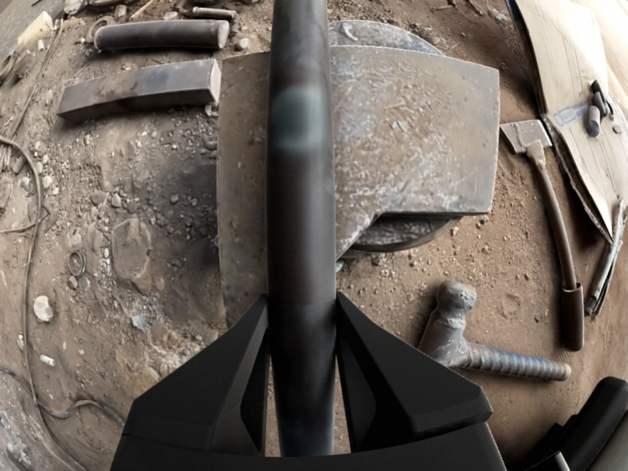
Q1. Could you estimate how far point (468, 24) is from the camera?
A1. 27.2 centimeters

Q2. Report the depth value at the steel bar at (105, 95).
A2. 20.2 centimeters

Q3. What distance is point (74, 305) from the camera at?
A3. 22.6 centimeters

